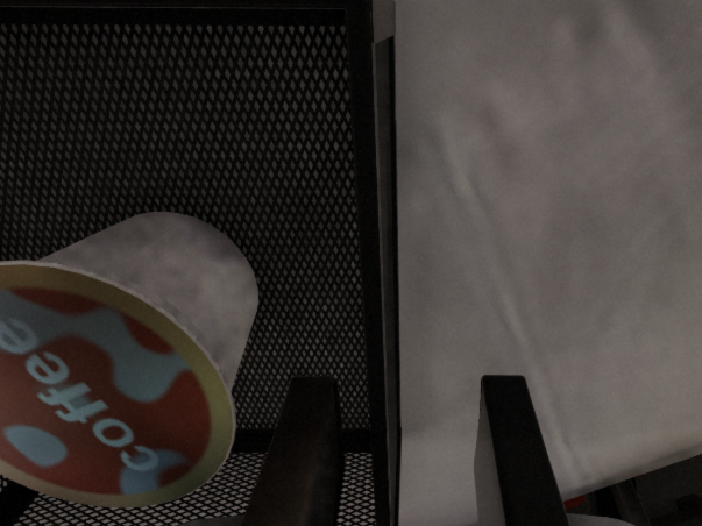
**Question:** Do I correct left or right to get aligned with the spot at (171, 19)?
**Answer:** left

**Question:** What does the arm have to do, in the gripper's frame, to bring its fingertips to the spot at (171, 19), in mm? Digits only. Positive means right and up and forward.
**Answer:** -42, 60, 39

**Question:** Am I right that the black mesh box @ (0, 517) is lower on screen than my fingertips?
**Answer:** yes

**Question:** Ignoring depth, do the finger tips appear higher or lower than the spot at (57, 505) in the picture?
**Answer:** higher

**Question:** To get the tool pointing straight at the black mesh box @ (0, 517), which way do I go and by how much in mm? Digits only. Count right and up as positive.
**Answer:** -100, -45

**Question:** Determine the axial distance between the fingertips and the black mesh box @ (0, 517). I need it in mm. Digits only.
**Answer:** 16

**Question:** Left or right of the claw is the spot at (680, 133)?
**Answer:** right

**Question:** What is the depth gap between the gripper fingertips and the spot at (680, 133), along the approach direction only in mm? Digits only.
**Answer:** 46

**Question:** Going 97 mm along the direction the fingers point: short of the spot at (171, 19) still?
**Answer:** no

